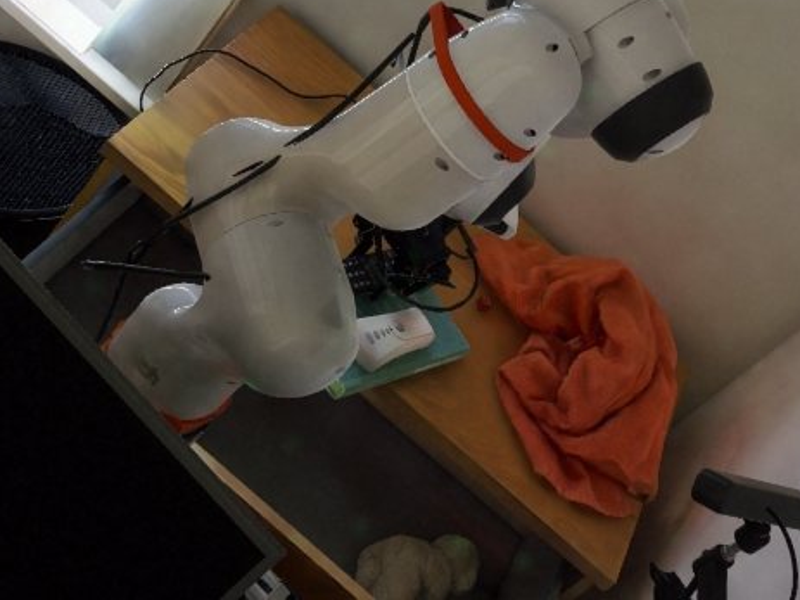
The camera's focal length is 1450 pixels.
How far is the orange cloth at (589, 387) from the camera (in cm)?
192.2
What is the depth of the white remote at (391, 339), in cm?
170.8
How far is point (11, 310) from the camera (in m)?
0.97
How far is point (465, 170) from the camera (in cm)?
109.7
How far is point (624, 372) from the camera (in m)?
1.81
